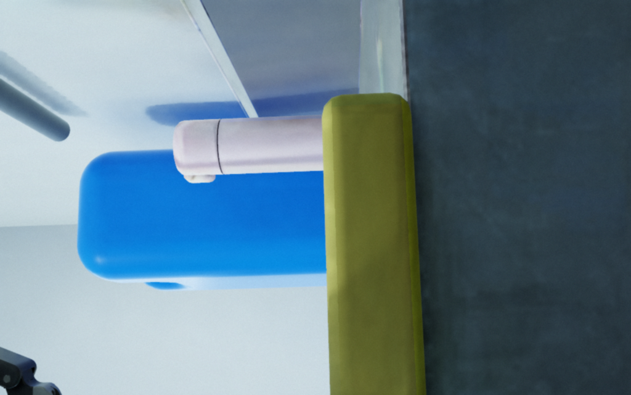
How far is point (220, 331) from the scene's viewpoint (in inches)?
79.65

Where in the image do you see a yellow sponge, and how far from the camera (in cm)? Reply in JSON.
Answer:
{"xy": [393, 320], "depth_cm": 15.2}

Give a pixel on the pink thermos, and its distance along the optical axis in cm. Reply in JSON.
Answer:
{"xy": [252, 151], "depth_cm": 71.7}

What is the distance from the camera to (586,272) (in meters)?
0.175

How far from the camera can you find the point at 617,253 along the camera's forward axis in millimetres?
175

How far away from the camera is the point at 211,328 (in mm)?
2026

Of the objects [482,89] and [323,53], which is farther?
[323,53]

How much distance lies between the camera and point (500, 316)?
175 millimetres

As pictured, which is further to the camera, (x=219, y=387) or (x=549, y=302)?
(x=219, y=387)

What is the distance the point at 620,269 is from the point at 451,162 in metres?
0.051

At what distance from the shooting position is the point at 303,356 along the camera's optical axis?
1999mm

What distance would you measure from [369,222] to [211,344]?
193.8 centimetres

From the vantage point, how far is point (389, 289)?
15.3 cm

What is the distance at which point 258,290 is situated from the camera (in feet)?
6.683

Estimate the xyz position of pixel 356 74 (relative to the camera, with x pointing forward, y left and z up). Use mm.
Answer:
(704, -42, 126)

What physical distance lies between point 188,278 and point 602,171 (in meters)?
0.740

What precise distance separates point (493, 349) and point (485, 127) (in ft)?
0.191

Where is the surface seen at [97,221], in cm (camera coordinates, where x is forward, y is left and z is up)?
(84.8, 27.1, -2.9)

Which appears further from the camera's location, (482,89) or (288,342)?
(288,342)
